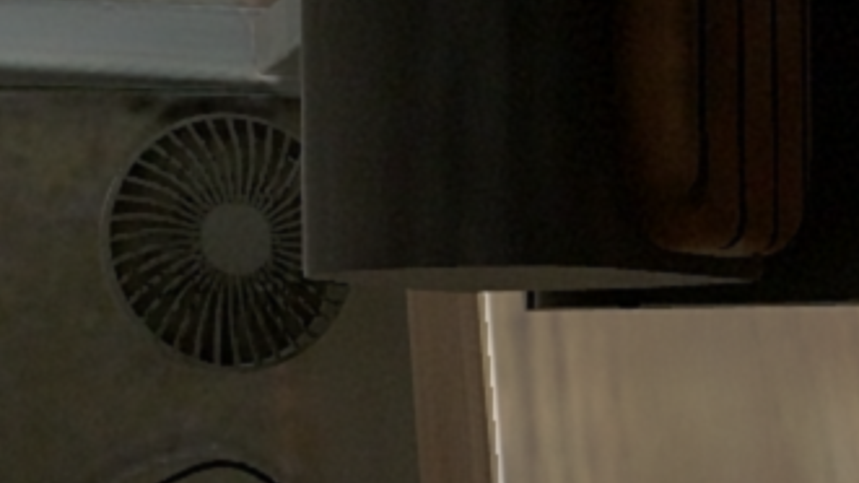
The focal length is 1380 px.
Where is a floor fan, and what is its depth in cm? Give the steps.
Pixel: (188, 190)
Endpoints: (171, 125), (259, 370)
Apparent size = sqrt((259 - 171)**2 + (370 - 125)**2) = 260 px
True size ~ 20.7 cm
Distance from the camera = focal length * true size / apparent size = 1380 * 20.7 / 260 = 109.9 cm
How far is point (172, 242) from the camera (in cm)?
106.0
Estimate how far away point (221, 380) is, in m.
1.152
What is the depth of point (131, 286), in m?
1.071
